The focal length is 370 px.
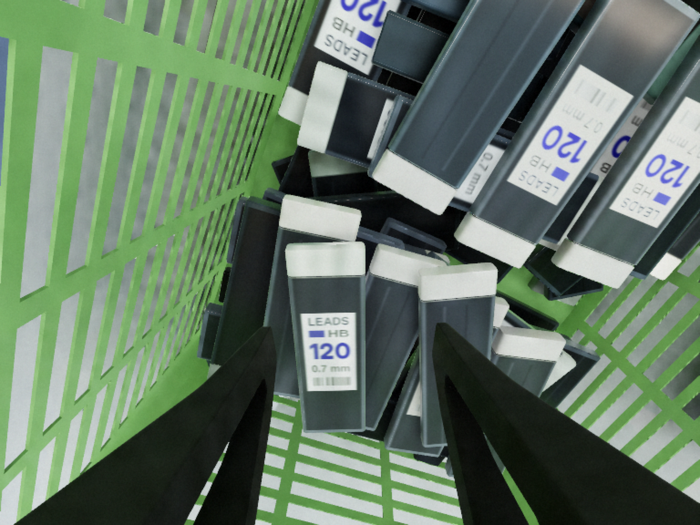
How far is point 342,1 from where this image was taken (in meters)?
0.137

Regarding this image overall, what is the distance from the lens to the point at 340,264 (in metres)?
0.148

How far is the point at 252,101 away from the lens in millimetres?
147

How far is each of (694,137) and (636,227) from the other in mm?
37

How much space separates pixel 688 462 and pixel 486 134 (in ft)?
1.190

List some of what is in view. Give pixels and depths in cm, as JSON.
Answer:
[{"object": "grey lead tube", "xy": [318, 347], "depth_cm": 16.5}, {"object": "green basket", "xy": [184, 375], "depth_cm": 22.1}, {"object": "grey refill case", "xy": [359, 101], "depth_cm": 14.4}, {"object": "grey lead case", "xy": [657, 169], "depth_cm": 14.1}]

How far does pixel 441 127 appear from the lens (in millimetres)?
134

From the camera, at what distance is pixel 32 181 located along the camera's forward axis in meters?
0.205

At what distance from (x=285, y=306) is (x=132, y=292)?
63 mm

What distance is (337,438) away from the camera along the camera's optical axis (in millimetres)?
293

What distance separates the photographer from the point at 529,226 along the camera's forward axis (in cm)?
15.0

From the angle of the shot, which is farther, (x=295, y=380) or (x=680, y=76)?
(x=295, y=380)

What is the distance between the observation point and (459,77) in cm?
12.7

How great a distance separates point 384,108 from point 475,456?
12.2 centimetres

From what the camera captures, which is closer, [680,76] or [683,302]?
[680,76]

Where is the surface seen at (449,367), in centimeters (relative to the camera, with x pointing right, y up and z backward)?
(2.6, -2.7, -9.5)

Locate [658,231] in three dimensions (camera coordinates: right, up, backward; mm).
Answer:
(127, 13, -152)

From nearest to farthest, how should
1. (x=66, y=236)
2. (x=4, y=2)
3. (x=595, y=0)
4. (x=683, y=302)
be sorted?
(x=4, y=2)
(x=66, y=236)
(x=595, y=0)
(x=683, y=302)
